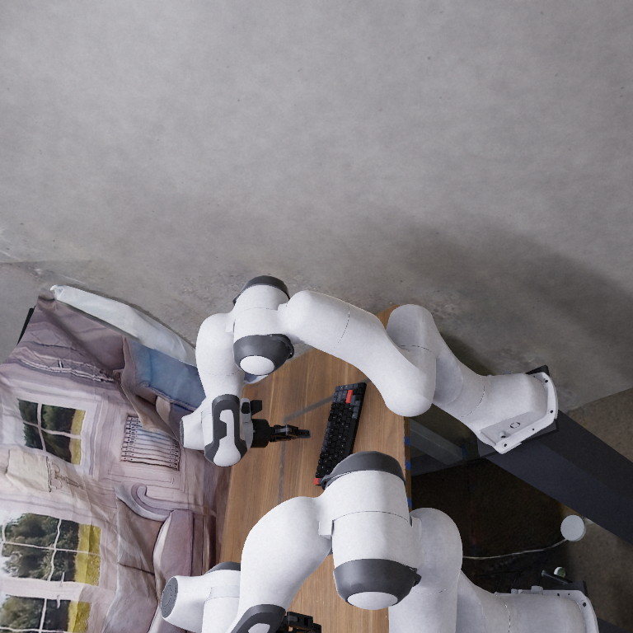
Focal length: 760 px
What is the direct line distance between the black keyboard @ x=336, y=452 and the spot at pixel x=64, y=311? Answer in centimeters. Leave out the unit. 92
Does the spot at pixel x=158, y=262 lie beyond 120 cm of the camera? Yep
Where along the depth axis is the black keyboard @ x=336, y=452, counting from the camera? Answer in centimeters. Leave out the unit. 214
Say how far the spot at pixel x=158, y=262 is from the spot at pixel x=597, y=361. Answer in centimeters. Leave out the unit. 143
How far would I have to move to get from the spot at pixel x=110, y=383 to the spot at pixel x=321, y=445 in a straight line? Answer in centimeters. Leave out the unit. 66
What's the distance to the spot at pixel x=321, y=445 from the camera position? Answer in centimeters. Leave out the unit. 224
